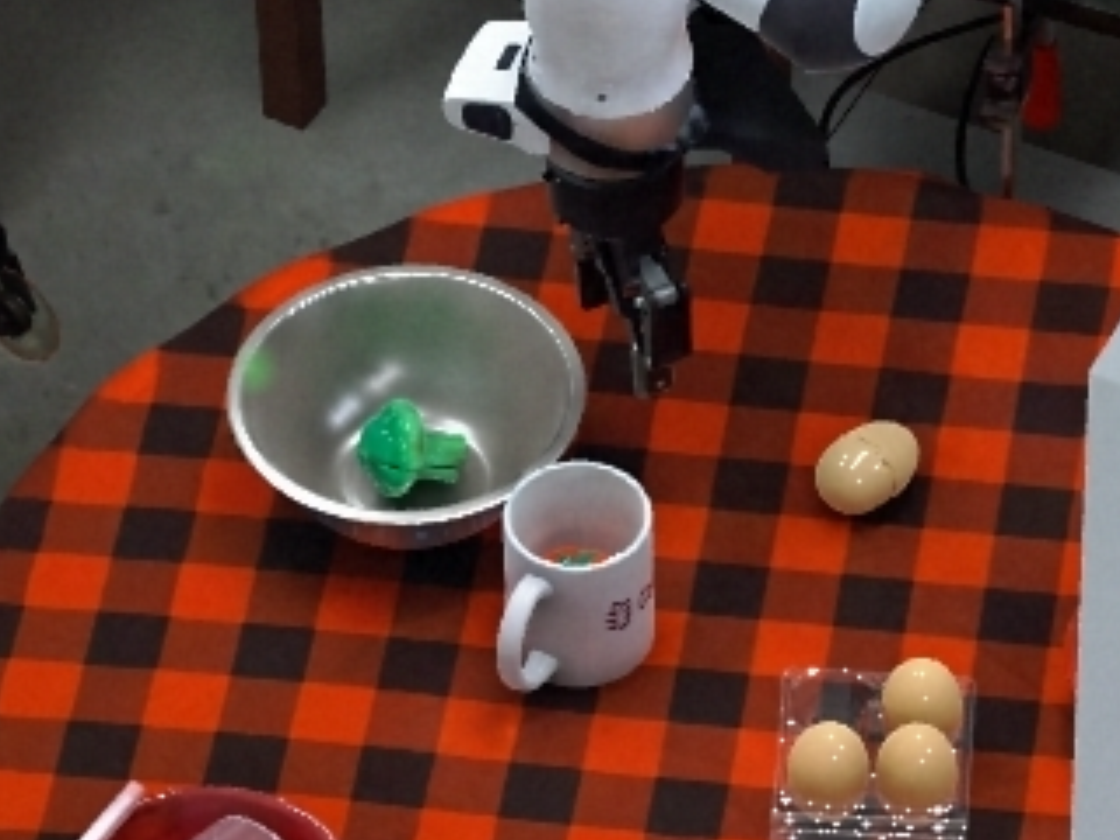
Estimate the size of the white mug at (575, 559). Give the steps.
Physical size ≈ 12.3 cm
Opposite edges: (575, 462), (575, 685)
Size in the image = 685 - 462 = 223 px
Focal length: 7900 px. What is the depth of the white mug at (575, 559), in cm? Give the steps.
Distance = focal length * physical size / size in the image = 7900 * 12.3 / 223 = 435.7 cm
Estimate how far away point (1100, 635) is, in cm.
247.3
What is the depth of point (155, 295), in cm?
559.7
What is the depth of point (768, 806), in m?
4.311
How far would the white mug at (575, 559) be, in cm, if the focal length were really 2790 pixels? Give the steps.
Distance = focal length * physical size / size in the image = 2790 * 12.3 / 223 = 153.9 cm
